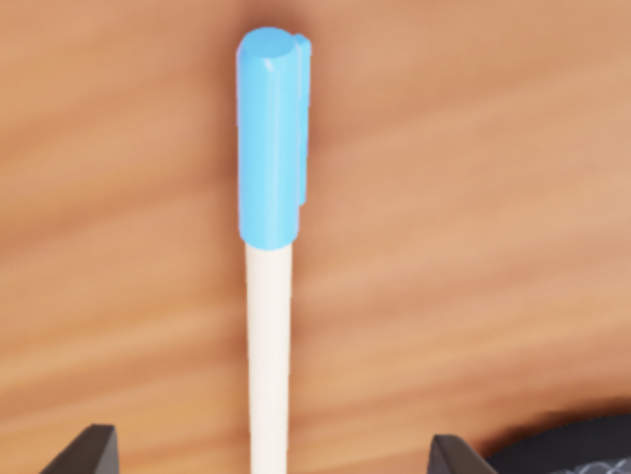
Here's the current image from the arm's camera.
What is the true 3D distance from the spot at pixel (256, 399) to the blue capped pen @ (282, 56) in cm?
Roughly 8.1 cm in a straight line.

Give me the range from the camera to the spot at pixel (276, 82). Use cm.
I'd say 14.5 cm.

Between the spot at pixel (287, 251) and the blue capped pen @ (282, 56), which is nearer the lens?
The blue capped pen @ (282, 56) is closest.

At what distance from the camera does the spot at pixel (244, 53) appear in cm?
14.5 cm, roughly.

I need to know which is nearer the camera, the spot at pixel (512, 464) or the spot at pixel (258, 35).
The spot at pixel (258, 35), by the look of it.

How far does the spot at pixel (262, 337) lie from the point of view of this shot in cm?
The spot at pixel (262, 337) sits about 18.6 cm away.

